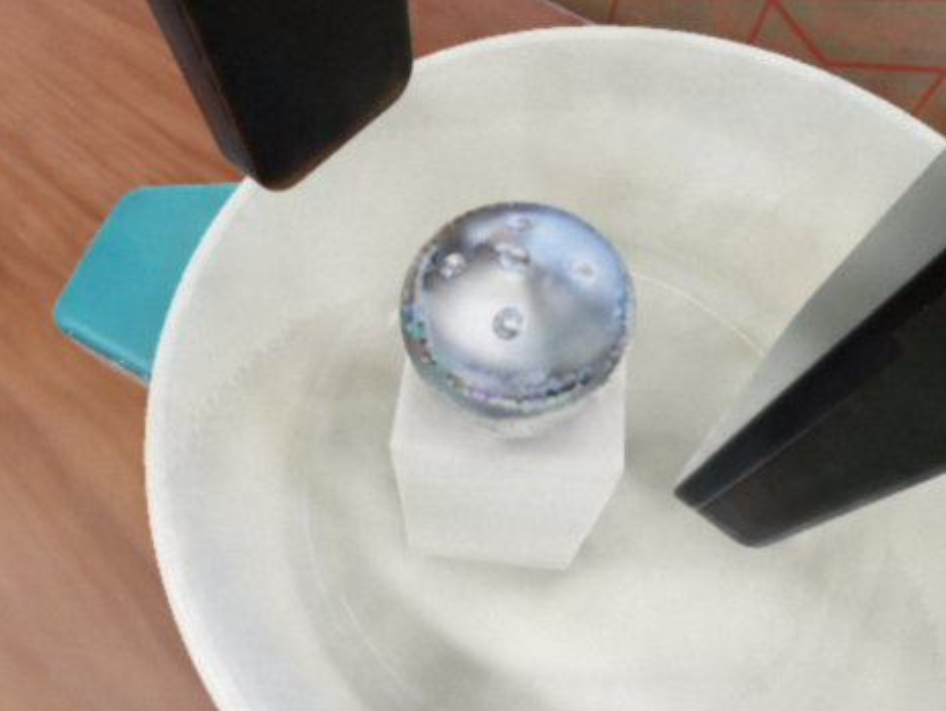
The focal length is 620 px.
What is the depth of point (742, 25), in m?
0.203
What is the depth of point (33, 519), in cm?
13.3
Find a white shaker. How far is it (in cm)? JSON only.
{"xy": [480, 335], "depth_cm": 5.9}
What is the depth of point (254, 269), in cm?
9.9
